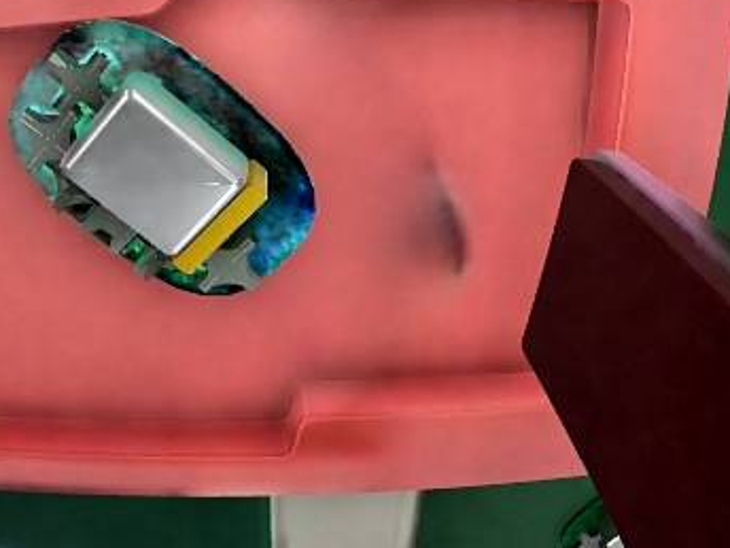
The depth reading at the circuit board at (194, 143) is 108 mm.
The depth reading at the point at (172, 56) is 111 mm.
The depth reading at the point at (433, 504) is 200 mm.
